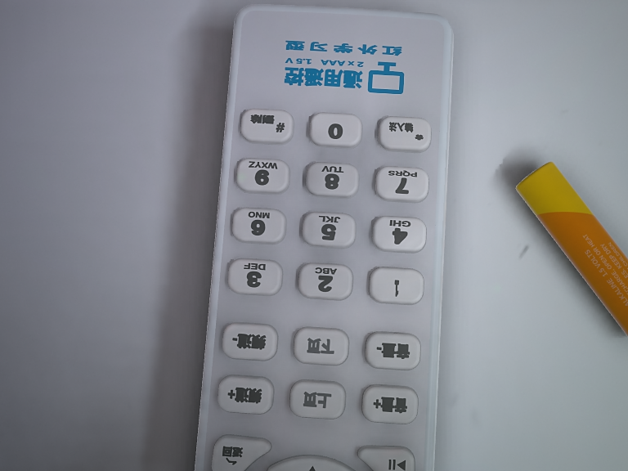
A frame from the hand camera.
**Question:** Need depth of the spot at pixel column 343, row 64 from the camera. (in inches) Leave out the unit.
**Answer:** 6

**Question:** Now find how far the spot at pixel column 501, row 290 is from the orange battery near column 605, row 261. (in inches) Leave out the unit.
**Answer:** 1

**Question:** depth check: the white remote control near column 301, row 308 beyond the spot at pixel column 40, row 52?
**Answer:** no

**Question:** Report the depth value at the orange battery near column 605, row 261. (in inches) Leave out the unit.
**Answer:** 6

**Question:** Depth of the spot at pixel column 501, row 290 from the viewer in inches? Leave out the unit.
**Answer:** 7

